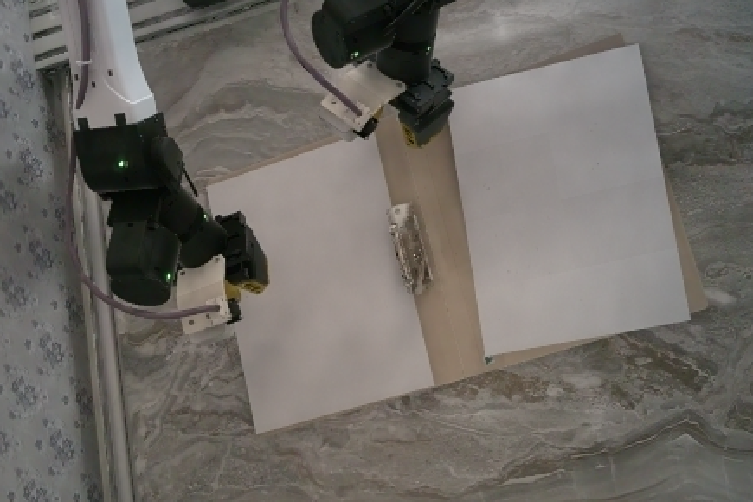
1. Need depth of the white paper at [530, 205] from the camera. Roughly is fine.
approximately 4 ft
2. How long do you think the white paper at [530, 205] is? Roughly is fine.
approximately 1 ft
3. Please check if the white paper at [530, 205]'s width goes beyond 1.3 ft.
no
